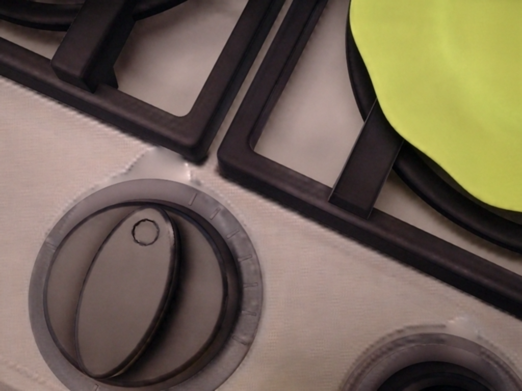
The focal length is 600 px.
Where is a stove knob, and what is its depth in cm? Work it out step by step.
Pixel: (164, 299)
Edge pixels: (42, 294), (239, 294)
Size in the image = 239 - 42 = 197 px
Physical size ≈ 4.6 cm
Depth = focal length · physical size / size in the image = 600 · 4.6 / 197 = 14.0 cm
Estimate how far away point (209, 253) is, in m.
0.143
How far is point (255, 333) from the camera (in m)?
0.149
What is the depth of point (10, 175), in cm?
16.0
